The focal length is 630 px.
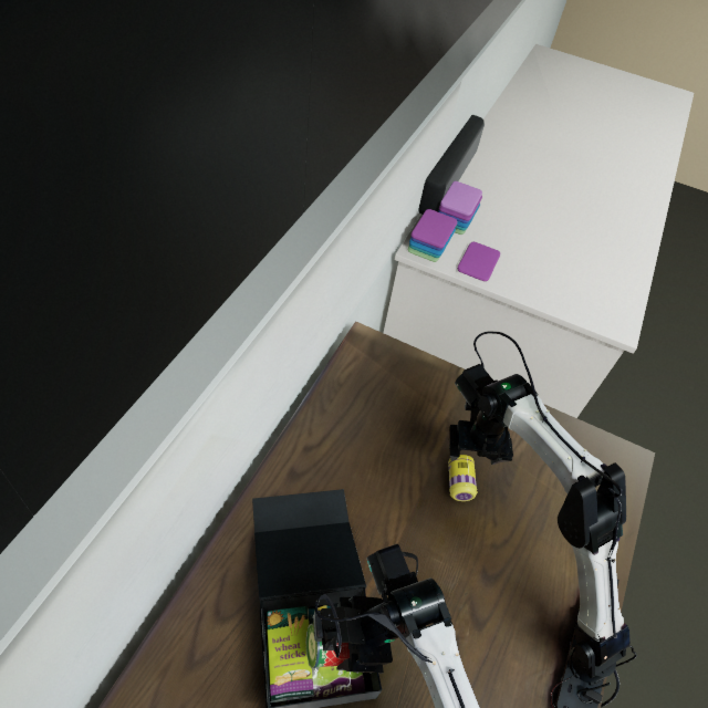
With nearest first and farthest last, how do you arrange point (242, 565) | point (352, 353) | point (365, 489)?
point (242, 565) < point (365, 489) < point (352, 353)

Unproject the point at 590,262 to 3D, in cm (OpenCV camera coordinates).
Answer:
(73.3, -28.3, 196.9)

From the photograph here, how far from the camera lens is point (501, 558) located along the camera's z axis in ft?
4.438

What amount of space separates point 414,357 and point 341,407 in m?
0.254

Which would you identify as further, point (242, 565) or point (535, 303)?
point (535, 303)

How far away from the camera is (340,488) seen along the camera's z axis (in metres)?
1.414

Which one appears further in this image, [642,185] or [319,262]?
[642,185]

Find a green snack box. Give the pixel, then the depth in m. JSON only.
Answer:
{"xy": [288, 673], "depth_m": 1.113}

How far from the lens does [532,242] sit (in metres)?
1.999

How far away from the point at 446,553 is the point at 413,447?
0.851 feet

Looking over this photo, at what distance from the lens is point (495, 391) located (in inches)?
44.18

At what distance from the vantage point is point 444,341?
211.0 centimetres

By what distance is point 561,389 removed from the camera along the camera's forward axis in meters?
2.036

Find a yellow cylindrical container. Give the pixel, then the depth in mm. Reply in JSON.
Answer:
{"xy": [465, 469], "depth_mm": 1409}

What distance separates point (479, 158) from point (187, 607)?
174.4 cm

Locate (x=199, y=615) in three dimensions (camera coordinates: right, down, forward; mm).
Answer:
(-297, 503, 1220)

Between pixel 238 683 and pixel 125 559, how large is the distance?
1.079 ft

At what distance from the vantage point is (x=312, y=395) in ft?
5.116

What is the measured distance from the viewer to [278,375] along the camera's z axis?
1.391 m
